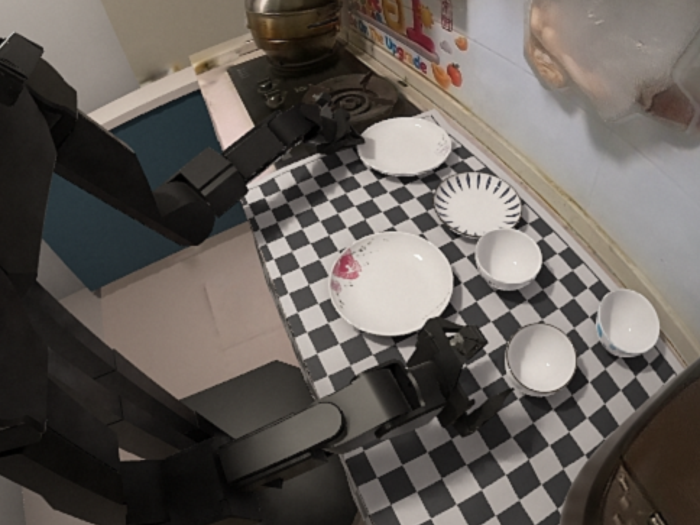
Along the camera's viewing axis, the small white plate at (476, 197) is 81.7 centimetres out.
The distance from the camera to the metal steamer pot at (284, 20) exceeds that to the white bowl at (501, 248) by 36.2 centimetres.
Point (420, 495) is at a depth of 50.8 centimetres.
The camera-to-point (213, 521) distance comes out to 36.9 centimetres.
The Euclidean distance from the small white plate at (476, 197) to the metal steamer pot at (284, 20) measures 77.5 centimetres.
